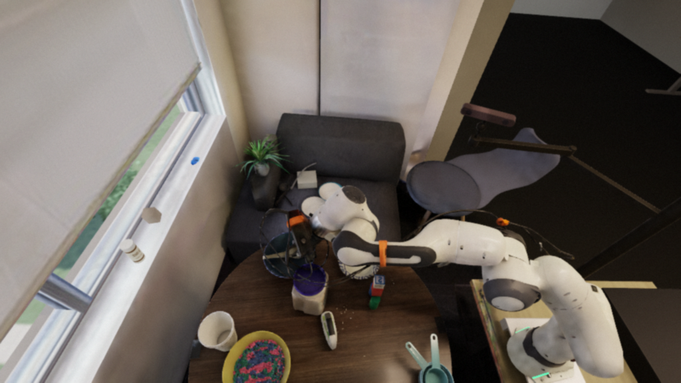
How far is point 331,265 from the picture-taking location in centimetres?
104.1

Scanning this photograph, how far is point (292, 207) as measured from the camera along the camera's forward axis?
199.4 centimetres

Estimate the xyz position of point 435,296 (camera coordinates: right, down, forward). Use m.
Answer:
(0.682, 0.759, 2.088)

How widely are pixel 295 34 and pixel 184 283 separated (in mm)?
1591

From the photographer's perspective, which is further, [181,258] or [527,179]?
[527,179]

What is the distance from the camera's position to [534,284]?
27.18 inches

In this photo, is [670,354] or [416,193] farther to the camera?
[416,193]

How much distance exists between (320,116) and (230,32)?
775 mm

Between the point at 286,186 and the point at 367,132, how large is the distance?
69.7cm

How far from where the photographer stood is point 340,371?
82.8cm

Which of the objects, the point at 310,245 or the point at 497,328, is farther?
the point at 497,328

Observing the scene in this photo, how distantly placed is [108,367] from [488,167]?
2443 millimetres

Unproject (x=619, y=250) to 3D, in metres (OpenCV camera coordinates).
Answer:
(0.990, 0.209, 1.029)

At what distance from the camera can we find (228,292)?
95.9 cm

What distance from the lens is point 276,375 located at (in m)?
0.792

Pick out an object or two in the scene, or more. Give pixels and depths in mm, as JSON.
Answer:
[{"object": "yellow bowl", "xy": [242, 345], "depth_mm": 818}, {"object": "white cup", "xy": [220, 327], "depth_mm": 855}, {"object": "small teal measuring cup", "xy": [431, 374], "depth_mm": 813}]

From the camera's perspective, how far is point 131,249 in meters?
1.139

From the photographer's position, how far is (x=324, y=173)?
219.0cm
